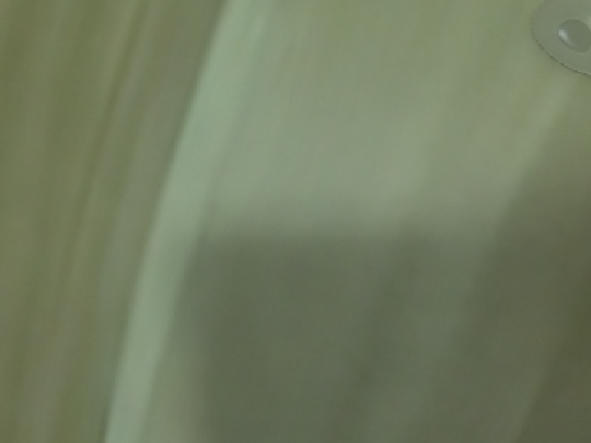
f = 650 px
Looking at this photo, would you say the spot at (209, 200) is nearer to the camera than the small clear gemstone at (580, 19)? Nope.
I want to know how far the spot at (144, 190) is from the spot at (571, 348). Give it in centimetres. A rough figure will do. About 9 centimetres apart.
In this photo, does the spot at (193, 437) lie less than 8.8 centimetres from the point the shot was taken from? Nope.
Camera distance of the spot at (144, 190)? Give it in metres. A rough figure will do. About 0.12 metres.
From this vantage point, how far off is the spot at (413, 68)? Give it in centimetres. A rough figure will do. Somewhere near 11 centimetres.
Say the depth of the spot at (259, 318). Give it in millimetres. I'd estimate 121 millimetres.
